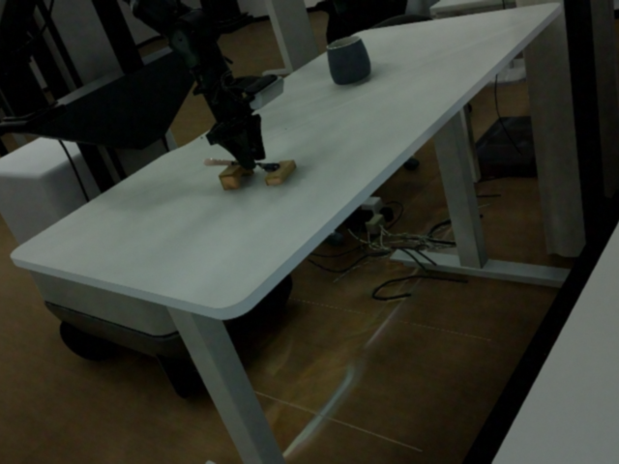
Depth-wise, the spot at column 57, row 57 exceeds the wooden block at column 284, row 171 by 0.49 meters.
The estimated depth of the blue-grey cup at column 341, row 58 from the camera is 1.37 meters.
Checking the spot at column 42, row 253 against the spot at column 439, row 212, the one with less depth is the spot at column 42, row 253.
The Euclidean distance from the wooden block at column 284, row 171 to the blue-grey cup at column 341, row 58 measures 0.45 meters.
In this image, the depth of the spot at column 533, row 23 is roughly 1.40 meters.
The direct distance between the spot at column 533, row 23 and the spot at column 439, row 212 works out to 1.00 meters.
